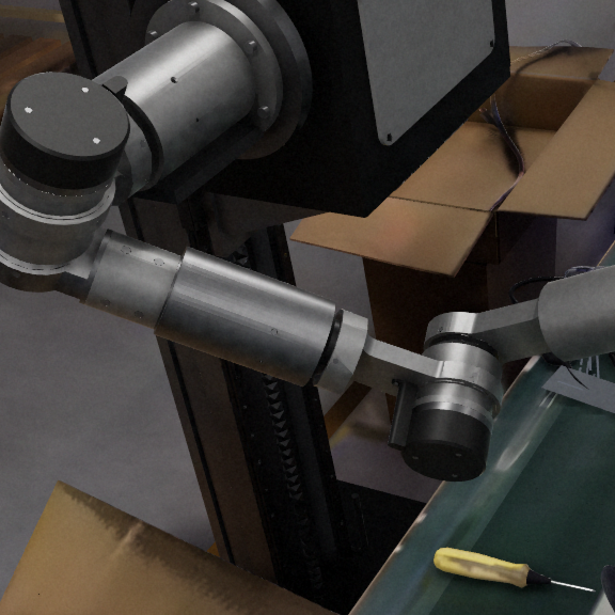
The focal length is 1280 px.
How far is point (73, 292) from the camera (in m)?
0.87
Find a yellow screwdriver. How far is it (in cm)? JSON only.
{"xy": [481, 565], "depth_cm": 115.0}
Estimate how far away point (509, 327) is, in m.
0.93
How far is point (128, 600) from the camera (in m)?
1.34
